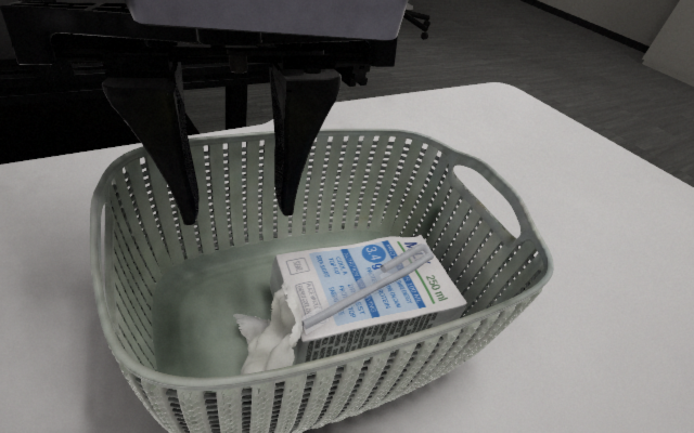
Let me know the depth of the white crumpled paper seen at column 275, row 349.
[A] 5 inches [B] 8 inches
[B] 8 inches

Which sits in front relative to the camera, the surface at column 301, row 31 or the green basket seen at column 177, row 337?
[A] the green basket seen at column 177, row 337 [B] the surface at column 301, row 31
[B] the surface at column 301, row 31

Is the surface at column 10, row 83 more distant from the camera than 10 inches?
[A] No [B] Yes
[B] Yes

Now find how far the green basket seen at column 177, row 337 is from the surface at column 10, row 83.
[A] 15 inches [B] 8 inches
[A] 15 inches

the surface at column 690, row 228 or the surface at column 360, row 410 nearer to camera
[A] the surface at column 690, row 228 [B] the surface at column 360, row 410
[B] the surface at column 360, row 410

